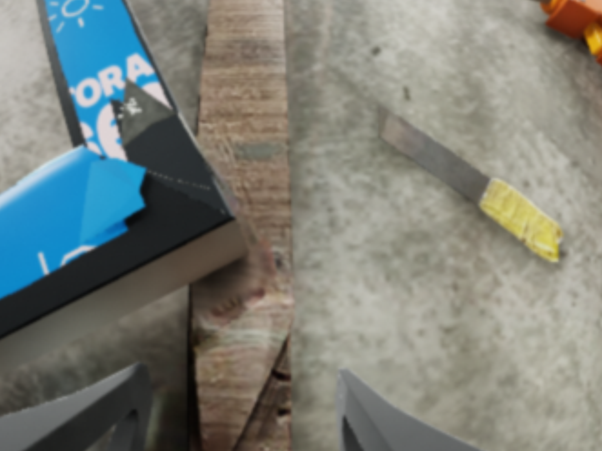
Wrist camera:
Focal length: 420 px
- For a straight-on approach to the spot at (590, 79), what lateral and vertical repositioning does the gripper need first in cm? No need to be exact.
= 22 to the right and 10 up
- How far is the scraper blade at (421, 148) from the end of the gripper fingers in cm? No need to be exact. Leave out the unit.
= 14
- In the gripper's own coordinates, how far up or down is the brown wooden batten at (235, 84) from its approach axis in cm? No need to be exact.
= 9 up
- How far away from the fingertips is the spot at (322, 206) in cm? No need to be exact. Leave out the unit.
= 10
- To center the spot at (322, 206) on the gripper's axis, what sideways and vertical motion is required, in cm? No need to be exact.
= 3 to the right and 3 up
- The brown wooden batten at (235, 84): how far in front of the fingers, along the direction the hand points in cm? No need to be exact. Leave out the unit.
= 8
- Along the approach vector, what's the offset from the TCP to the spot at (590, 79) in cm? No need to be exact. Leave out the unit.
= 14
